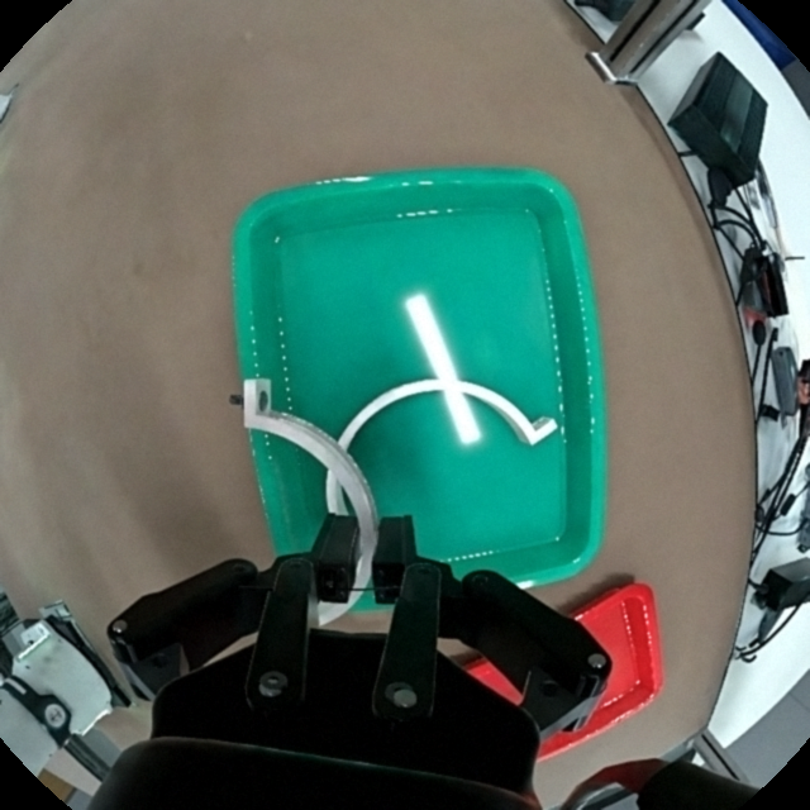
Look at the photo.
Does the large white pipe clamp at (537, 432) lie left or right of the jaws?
Right for the large white pipe clamp at (537, 432).

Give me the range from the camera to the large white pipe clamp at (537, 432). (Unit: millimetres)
Looks like 250 mm.

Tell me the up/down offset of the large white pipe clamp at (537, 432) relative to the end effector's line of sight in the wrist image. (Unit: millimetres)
Around 35 mm up, I think.

